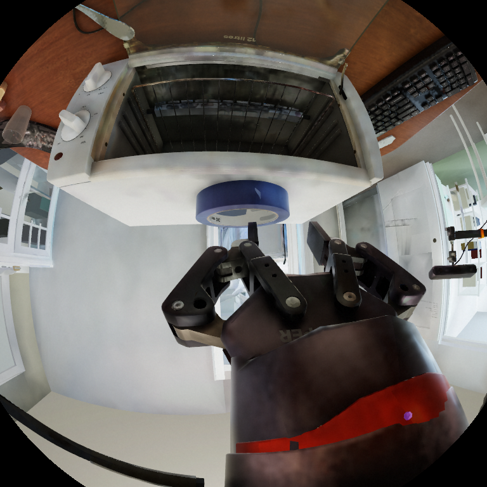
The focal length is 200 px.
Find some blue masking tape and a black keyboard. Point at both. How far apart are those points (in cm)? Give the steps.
Blue masking tape: at (215, 201), depth ≈ 18.3 cm
Black keyboard: at (395, 89), depth ≈ 18.6 cm
Offset across the image ≈ 34.3 cm
Depth offset = 18.6 - 18.3 = 0.3 cm
Total distance = sqrt(offset across the image^2 + depth offset^2) = sqrt(34.3^2 + 0.3^2) = 34.3 cm
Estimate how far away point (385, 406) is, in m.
0.021
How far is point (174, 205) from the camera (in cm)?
24.2
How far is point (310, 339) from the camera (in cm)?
4.3
